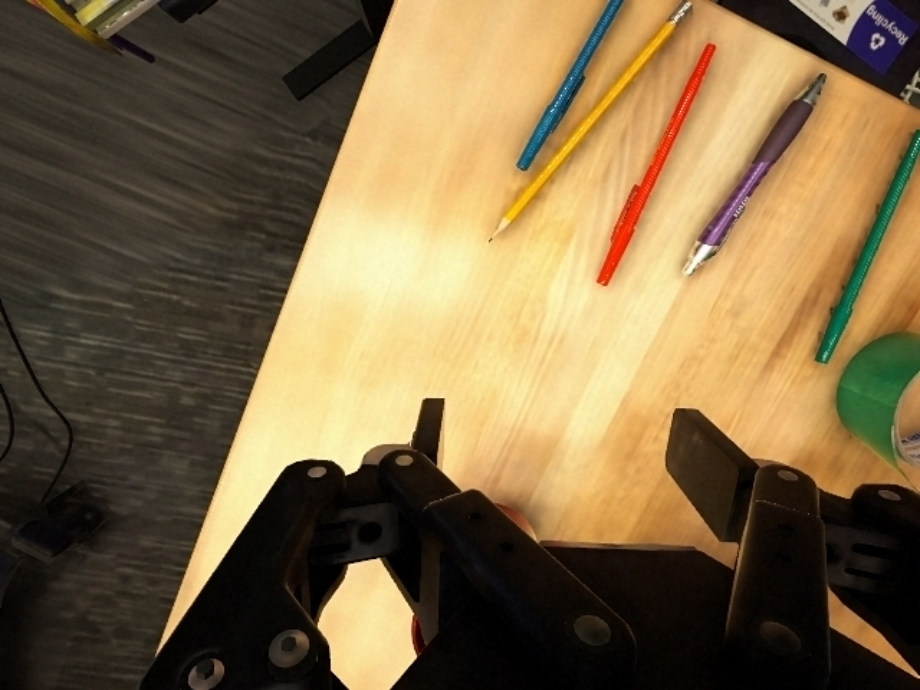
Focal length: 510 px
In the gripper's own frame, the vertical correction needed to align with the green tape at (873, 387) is 5.1 centimetres down.
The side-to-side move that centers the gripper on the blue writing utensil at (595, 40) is 4.6 centimetres right.
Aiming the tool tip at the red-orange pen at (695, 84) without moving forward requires 10.7 centimetres right and 12.8 centimetres up.
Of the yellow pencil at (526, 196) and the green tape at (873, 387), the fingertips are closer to the yellow pencil.
